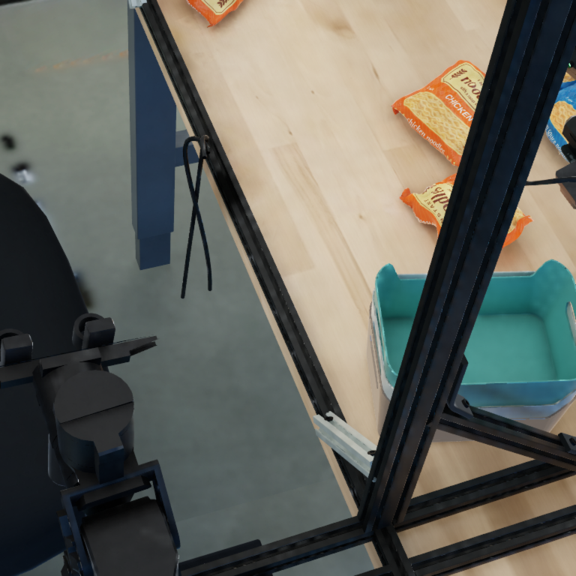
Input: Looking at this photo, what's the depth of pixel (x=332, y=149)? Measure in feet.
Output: approx. 4.8 ft
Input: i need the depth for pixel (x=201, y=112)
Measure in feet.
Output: approx. 4.8 ft
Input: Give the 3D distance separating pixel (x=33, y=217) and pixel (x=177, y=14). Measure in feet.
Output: approx. 1.1 ft
